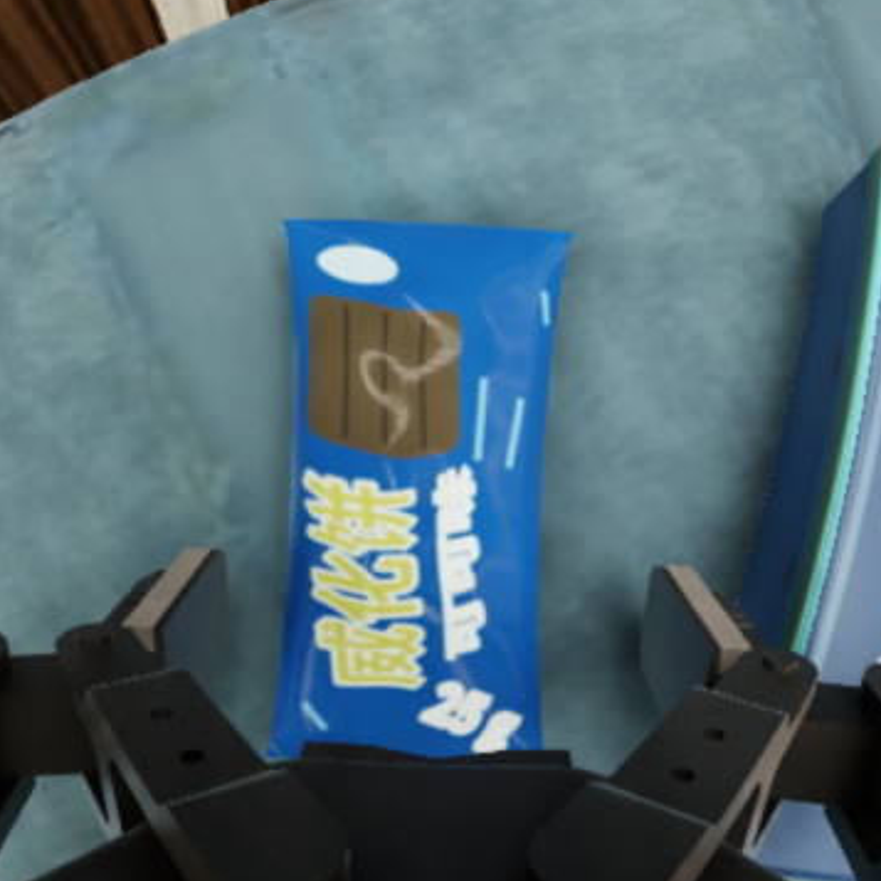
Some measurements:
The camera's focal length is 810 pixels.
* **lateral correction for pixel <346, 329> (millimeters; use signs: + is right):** -17
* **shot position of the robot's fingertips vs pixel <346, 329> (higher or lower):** lower
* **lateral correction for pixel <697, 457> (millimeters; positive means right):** 59
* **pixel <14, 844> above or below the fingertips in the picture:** below
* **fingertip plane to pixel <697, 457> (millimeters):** 28
